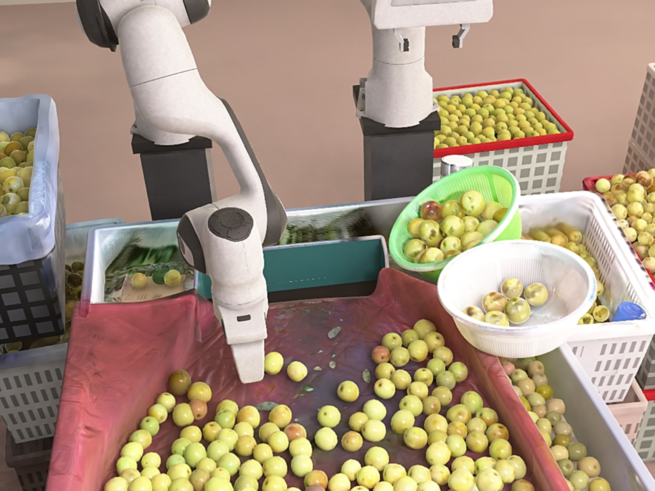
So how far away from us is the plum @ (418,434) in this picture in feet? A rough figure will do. approx. 4 ft
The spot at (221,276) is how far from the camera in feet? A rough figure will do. approx. 4 ft
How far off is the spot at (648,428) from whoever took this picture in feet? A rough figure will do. approx. 7 ft
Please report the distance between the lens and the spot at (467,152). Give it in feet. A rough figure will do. approx. 8 ft
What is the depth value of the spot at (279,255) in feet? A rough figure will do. approx. 6 ft
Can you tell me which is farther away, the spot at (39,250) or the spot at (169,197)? the spot at (169,197)
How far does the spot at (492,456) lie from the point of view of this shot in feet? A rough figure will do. approx. 4 ft
